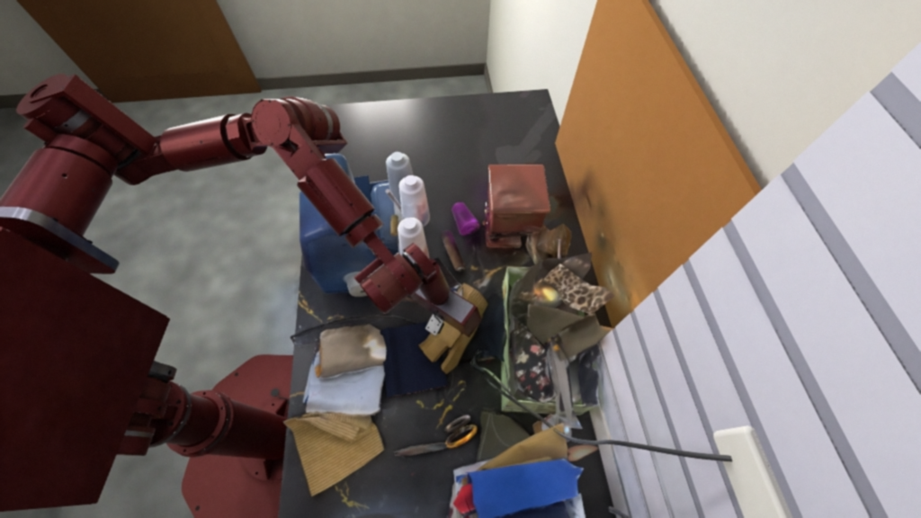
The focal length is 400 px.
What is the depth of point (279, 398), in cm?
139.7
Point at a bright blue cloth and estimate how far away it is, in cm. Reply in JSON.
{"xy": [555, 486], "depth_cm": 65.4}
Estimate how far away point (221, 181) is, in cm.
215.3
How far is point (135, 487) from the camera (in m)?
1.465
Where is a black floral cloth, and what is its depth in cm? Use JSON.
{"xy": [532, 381], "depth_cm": 78.3}
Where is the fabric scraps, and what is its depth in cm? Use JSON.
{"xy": [558, 287], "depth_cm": 84.4}
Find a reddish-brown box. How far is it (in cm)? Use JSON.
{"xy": [512, 208], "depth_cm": 87.9}
